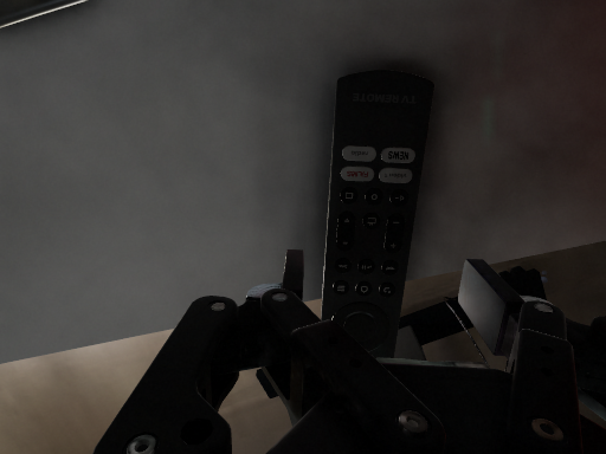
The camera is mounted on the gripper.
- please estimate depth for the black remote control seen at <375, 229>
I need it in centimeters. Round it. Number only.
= 17
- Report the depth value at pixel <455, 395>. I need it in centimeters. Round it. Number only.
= 9
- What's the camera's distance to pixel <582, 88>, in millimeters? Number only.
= 164
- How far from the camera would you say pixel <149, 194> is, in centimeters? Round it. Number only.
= 18
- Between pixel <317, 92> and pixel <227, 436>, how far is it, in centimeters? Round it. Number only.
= 14
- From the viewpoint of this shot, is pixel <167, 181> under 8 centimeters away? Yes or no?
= no
